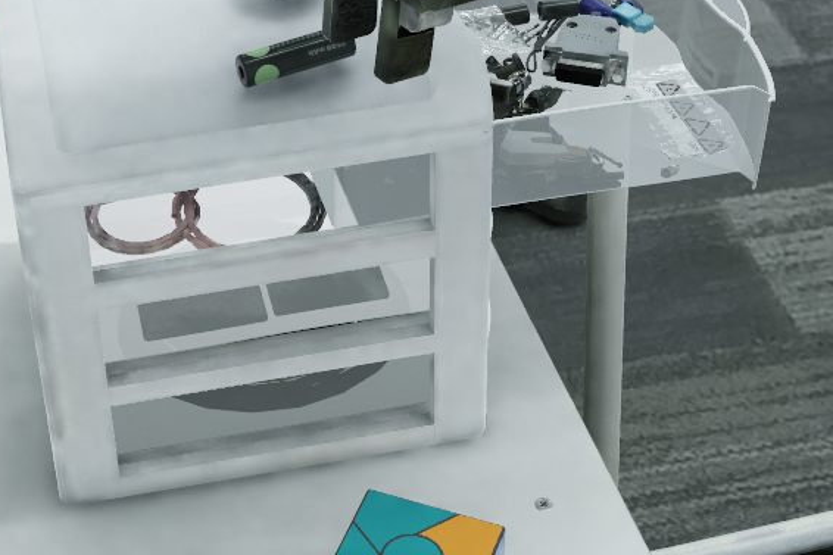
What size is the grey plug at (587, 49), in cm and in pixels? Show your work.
Actual span: about 3.9 cm
Opposite edges: (544, 44), (628, 55)
Span in pixels = sqrt((628 - 544)^2 + (55 - 44)^2) = 85 px
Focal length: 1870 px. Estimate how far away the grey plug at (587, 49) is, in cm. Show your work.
Distance = focal length * actual span / span in pixels = 1870 * 3.9 / 85 = 85.8 cm
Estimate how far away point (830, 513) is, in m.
1.79
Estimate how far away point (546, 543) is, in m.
0.79
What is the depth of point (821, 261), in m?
2.14
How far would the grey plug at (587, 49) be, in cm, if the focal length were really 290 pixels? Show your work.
Distance = focal length * actual span / span in pixels = 290 * 3.9 / 85 = 13.3 cm
